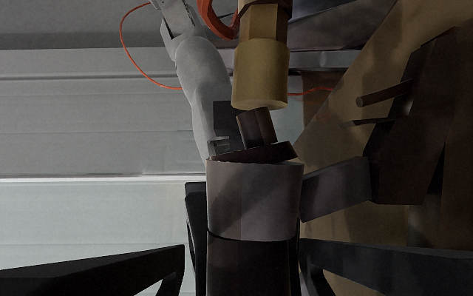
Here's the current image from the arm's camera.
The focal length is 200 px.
If you compare pixel column 234, row 121 and the orange air hose, the one nearest the gripper jaws is pixel column 234, row 121.
For the fingertips to be even with pixel column 352, row 226, the arm must advance 9.8 cm.
To be in line with pixel column 215, row 107, the fingertips should slide 2.0 cm to the left.
